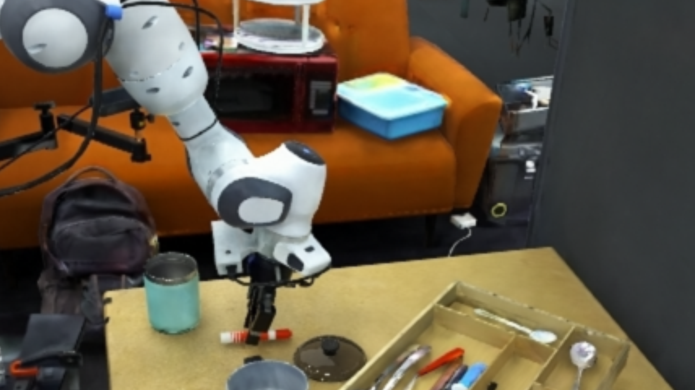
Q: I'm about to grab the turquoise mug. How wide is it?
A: 9cm
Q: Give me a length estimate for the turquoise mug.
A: 14cm
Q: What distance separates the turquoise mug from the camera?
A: 150cm
